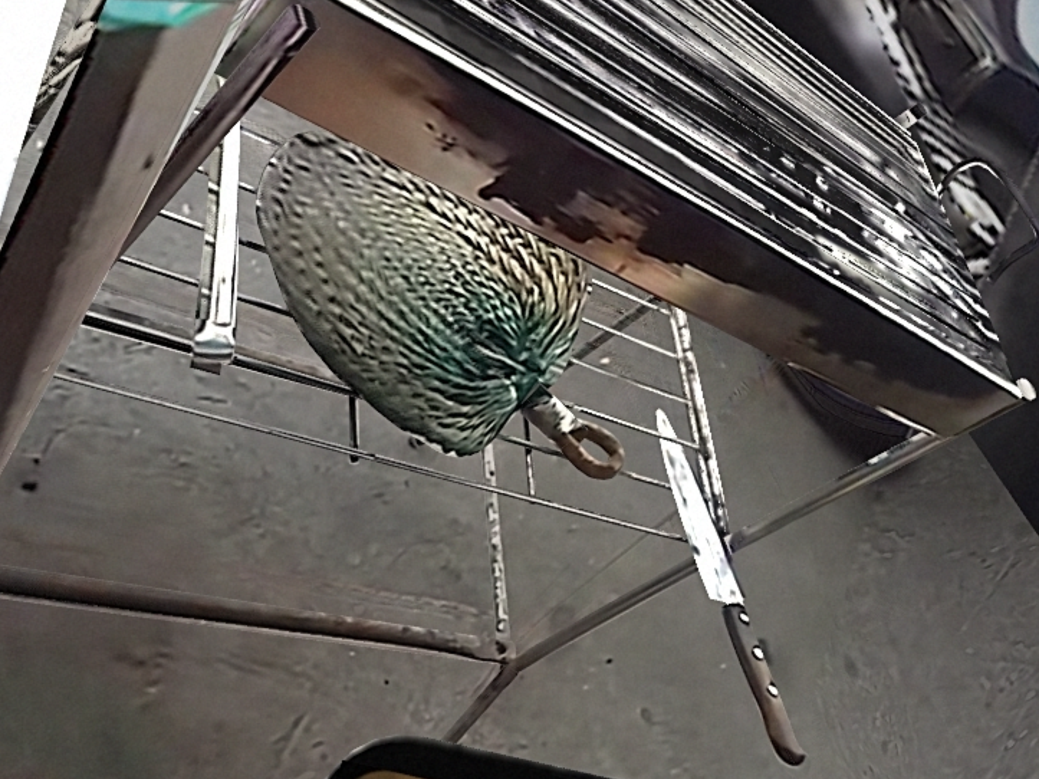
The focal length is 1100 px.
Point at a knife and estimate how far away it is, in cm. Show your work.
Position in the image: (691, 513)
Edges: (665, 439), (801, 778)
Span in the image = √((801 − 665)² + (778 − 439)²) = 365 px
Actual span ≈ 28.4 cm
Distance = focal length × actual span ÷ span in the image = 1100 × 28.4 ÷ 365 = 85.6 cm
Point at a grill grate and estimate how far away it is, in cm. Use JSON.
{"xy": [637, 128], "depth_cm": 53.4}
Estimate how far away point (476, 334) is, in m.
0.808
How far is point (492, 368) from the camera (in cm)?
79.6
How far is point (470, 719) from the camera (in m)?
1.046
